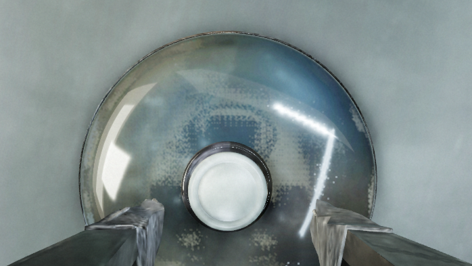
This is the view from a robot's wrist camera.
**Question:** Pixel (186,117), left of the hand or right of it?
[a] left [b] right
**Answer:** [a]

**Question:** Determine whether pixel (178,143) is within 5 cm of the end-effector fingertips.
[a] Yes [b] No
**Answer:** [a]

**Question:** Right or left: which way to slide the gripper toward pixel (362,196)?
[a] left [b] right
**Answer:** [b]

